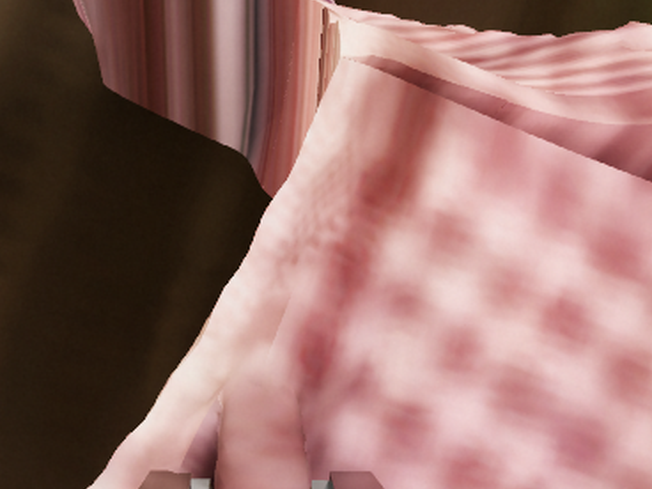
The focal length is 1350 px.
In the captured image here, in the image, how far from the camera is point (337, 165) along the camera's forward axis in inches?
6.12

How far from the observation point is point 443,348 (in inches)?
6.04

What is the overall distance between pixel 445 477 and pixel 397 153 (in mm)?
37

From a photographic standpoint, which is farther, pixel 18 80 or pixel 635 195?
pixel 18 80

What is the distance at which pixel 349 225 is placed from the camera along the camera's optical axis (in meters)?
0.154

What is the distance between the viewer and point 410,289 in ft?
0.507

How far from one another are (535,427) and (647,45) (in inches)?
3.16

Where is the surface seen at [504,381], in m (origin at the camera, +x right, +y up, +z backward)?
(0.020, -0.016, -0.154)

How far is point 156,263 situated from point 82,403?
4.2 centimetres

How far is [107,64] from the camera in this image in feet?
0.893

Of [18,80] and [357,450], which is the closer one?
[357,450]

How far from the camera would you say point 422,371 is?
152mm

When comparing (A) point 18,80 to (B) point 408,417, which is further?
(A) point 18,80

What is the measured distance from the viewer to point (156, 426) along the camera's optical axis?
14.5 cm

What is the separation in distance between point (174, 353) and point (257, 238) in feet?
0.678

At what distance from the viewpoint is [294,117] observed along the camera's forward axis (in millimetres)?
257

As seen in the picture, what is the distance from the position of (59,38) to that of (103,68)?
0.077 m

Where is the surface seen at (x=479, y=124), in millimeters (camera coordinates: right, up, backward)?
(18, 14, -163)

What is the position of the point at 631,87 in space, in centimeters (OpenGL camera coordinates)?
(4.1, 2.1, -18.4)

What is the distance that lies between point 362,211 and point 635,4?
0.237m

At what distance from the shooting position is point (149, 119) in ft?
1.150
